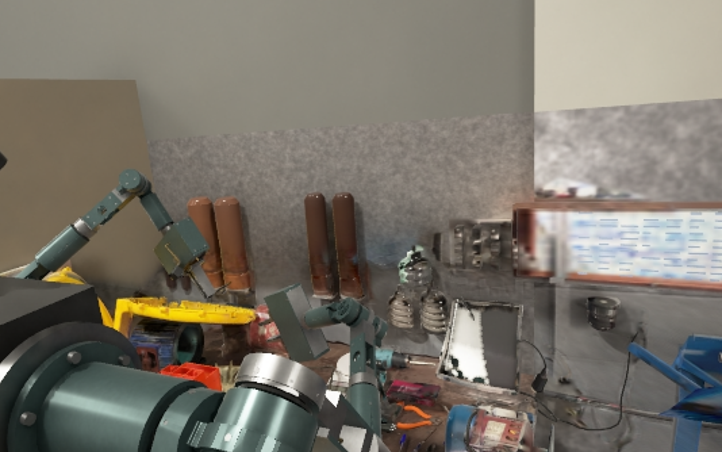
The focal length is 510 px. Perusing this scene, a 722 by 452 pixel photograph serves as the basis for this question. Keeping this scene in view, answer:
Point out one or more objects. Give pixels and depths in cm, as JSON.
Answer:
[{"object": "rectangular framed panel", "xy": [467, 357], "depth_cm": 134.3}, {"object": "yellow blower housing cover", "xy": [225, 317], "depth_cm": 137.7}]

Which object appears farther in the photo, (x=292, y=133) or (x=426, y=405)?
(x=292, y=133)

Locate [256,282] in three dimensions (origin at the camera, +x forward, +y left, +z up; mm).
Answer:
(1679, 353, -188)

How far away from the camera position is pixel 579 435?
1.369 m

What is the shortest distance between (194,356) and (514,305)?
95.7 centimetres

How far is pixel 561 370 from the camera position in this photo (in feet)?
4.408

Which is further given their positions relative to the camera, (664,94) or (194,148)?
(194,148)

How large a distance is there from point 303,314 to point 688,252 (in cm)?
86.7

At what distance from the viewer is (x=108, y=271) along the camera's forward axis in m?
1.572

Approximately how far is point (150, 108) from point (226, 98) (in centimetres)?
31.4

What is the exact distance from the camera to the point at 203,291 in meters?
1.110

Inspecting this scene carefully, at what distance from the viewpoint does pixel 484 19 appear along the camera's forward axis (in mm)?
1227

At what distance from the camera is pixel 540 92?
120.0cm

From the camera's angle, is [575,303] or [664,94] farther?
[575,303]

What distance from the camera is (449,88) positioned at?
1.296 meters

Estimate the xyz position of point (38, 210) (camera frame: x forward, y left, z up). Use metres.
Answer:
(1.352, 0.891, 0.043)

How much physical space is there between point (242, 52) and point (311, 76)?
23.9cm

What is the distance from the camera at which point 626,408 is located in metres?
1.302
